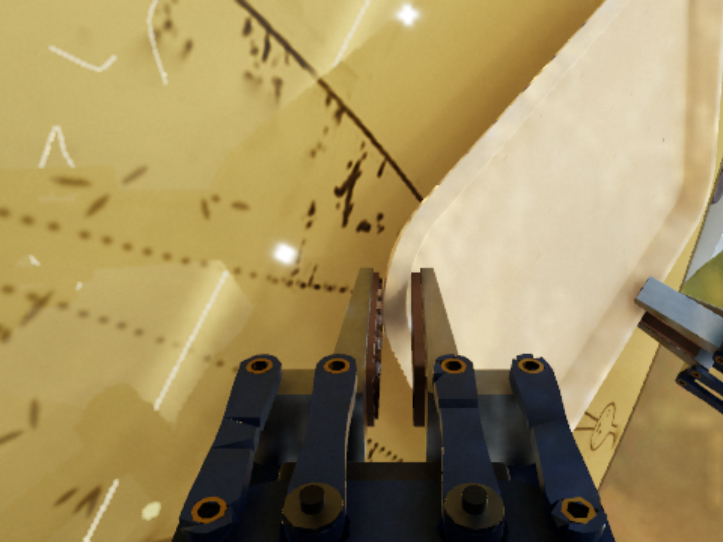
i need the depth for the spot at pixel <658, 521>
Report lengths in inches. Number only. 27
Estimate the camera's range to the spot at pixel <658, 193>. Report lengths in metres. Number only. 0.41
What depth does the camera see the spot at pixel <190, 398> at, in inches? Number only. 9
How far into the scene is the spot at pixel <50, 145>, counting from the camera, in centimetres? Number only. 17
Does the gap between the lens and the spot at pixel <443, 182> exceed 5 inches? yes
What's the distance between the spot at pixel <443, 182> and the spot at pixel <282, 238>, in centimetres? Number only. 6
